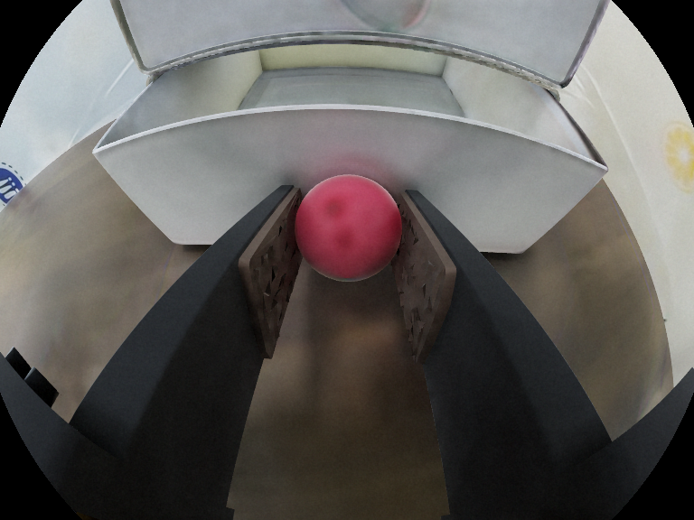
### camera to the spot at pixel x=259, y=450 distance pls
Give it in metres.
The spot at pixel x=259, y=450 sits about 0.08 metres away.

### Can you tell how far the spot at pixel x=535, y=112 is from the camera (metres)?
It's about 0.08 metres away.

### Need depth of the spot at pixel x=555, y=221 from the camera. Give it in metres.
Close to 0.08 metres.

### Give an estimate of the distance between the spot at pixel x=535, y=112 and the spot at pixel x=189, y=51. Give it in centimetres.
~15 centimetres

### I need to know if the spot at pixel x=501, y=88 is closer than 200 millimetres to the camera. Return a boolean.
true

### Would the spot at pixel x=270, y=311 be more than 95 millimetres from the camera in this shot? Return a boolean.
false

